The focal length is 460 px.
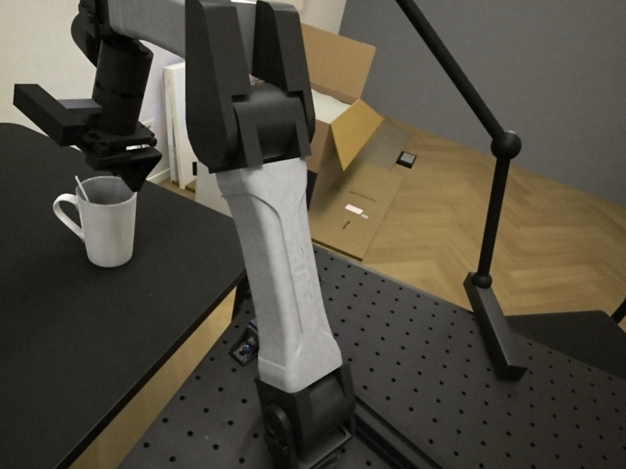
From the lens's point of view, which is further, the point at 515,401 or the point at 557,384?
the point at 557,384

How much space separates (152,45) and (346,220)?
1.201 m

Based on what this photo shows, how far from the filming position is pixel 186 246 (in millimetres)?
837

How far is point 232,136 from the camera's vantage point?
0.344 m

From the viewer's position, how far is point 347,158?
2.239m

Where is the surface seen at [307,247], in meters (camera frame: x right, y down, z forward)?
(-0.004, 0.012, 0.398)

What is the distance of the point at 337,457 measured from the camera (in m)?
0.447

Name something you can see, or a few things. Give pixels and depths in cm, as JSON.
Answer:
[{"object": "white cup", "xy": [116, 202], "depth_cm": 76.2}]

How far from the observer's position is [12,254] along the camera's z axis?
73.3 centimetres

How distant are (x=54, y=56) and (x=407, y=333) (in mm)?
1519

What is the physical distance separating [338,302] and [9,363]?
1.427ft

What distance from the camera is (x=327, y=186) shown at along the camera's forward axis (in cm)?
255.7

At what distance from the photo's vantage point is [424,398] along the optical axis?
0.573m

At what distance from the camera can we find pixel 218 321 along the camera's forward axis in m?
1.693

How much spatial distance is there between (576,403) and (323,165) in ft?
5.865

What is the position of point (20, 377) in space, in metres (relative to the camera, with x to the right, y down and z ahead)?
(-0.362, 0.177, 0.573)

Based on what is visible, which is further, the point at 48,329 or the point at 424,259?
the point at 424,259

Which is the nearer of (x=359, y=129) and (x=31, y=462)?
(x=31, y=462)
